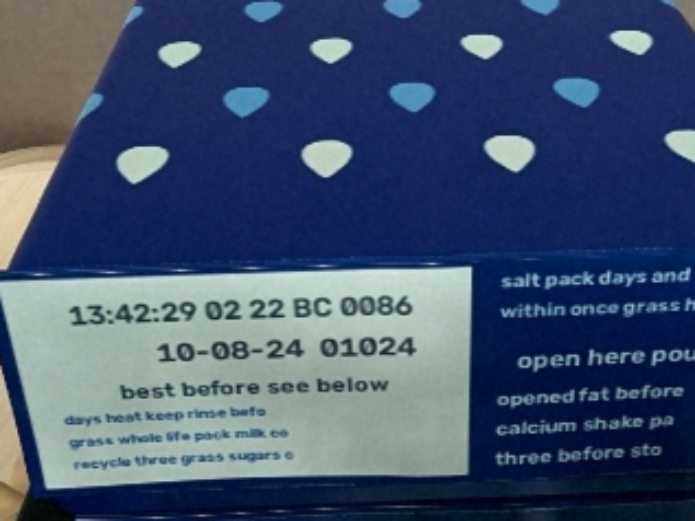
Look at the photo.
Ranking the surface at (544, 381) and the surface at (571, 112) by distance from the camera, which comes out farther?
1. the surface at (571, 112)
2. the surface at (544, 381)
1
What depth would a depth sensor at the camera report for the surface at (428, 145)?
1. 6.3 cm
2. 3.4 cm
3. 11.5 cm
3
Depth to the surface at (351, 145), please.
1. 11.6 cm
2. 19.6 cm
1
Quick one: depth of the surface at (689, 62)?
1. 8.0 cm
2. 13.2 cm
2
